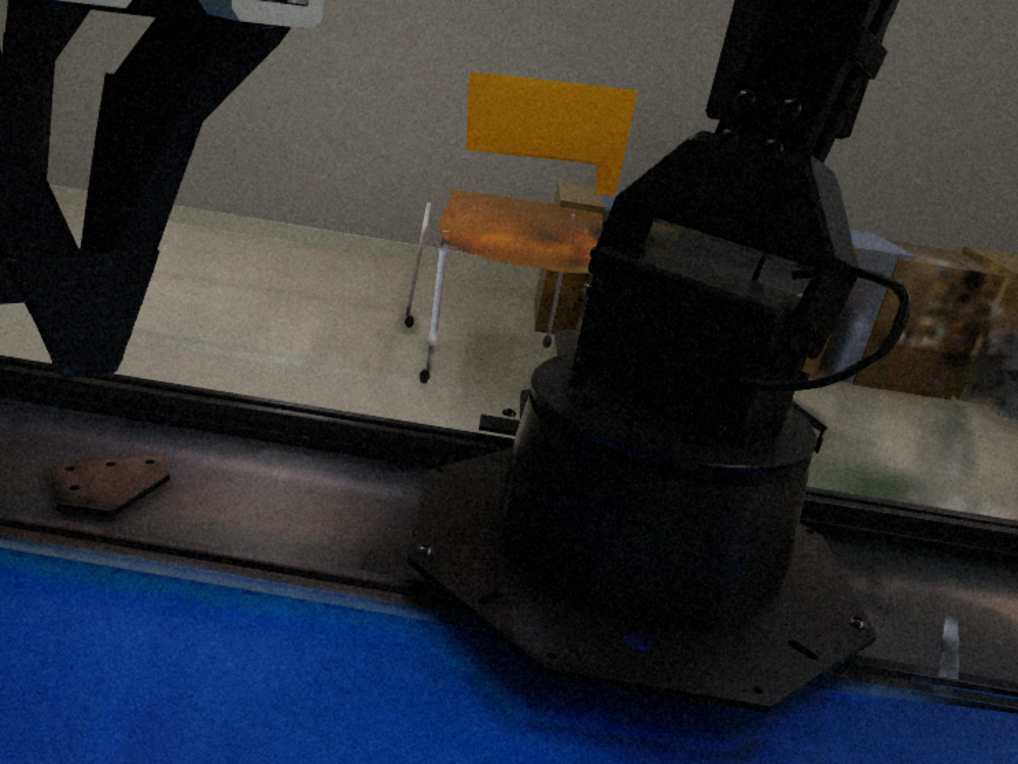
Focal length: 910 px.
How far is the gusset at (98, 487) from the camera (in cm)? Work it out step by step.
Actual size ≈ 5.5 cm
Edges: (53, 491), (164, 482)
Apparent size = √((164 - 53)² + (491 - 482)²) = 111 px
Distance = focal length · actual size / apparent size = 910 · 5.5 / 111 = 45.1 cm
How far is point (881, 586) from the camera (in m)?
0.50
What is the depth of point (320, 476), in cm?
51.8
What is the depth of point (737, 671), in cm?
35.1
